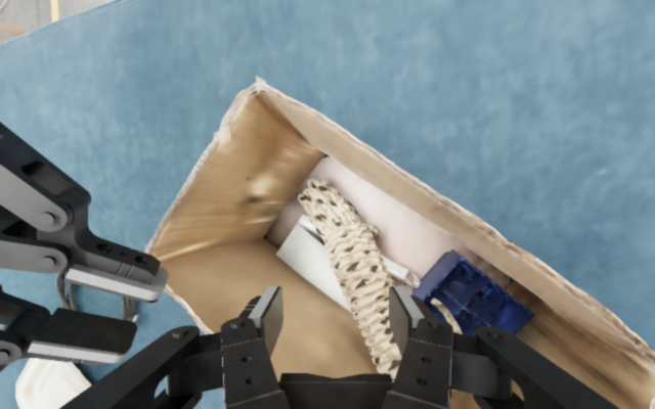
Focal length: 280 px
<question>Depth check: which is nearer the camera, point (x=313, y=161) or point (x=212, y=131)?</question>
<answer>point (x=313, y=161)</answer>
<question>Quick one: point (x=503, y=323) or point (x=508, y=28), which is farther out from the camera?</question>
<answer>point (x=508, y=28)</answer>
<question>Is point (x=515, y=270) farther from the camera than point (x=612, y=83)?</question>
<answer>No</answer>
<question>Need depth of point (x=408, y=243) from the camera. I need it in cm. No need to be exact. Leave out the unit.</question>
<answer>28</answer>
